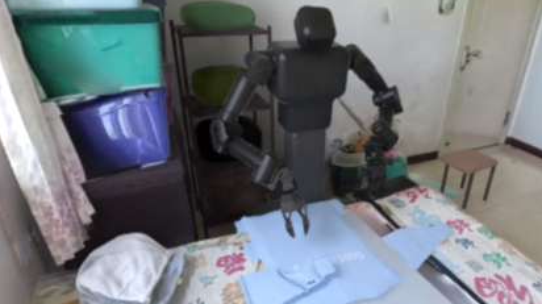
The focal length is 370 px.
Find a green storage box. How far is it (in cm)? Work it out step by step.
Position in the image: (107, 48)
Opposite edges: (85, 9), (89, 95)
Size in the image = √((89 - 85)² + (95 - 9)²) = 86 px
Real size ≈ 27.6 cm
Depth = focal length × real size / size in the image = 370 × 27.6 / 86 = 118.7 cm
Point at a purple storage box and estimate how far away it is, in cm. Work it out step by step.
Position in the image: (95, 124)
Opposite edges: (103, 94), (115, 174)
Size in the image = √((115 - 103)² + (174 - 94)²) = 81 px
Real size ≈ 30.1 cm
Depth = focal length × real size / size in the image = 370 × 30.1 / 81 = 137.5 cm
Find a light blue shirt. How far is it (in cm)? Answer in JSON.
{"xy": [329, 275], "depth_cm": 137.3}
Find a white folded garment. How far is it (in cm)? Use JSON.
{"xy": [130, 267], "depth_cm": 125.2}
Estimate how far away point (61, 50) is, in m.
1.179
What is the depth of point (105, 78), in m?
1.269
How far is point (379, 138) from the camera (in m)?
1.704
